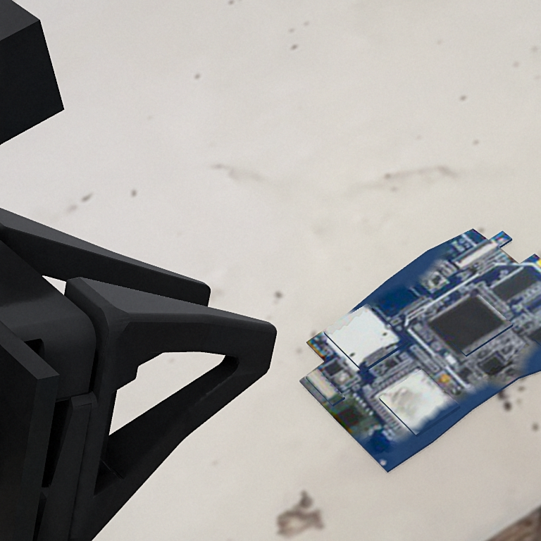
Seen from the camera, of the blue circuit board at (427, 319) and the spot at pixel (196, 418) the further one is the blue circuit board at (427, 319).
Between the spot at pixel (439, 349) and the spot at pixel (8, 276), the nearer to the camera turns out to be the spot at pixel (8, 276).
The distance between the camera and the spot at pixel (65, 401) comes out to 45 cm.
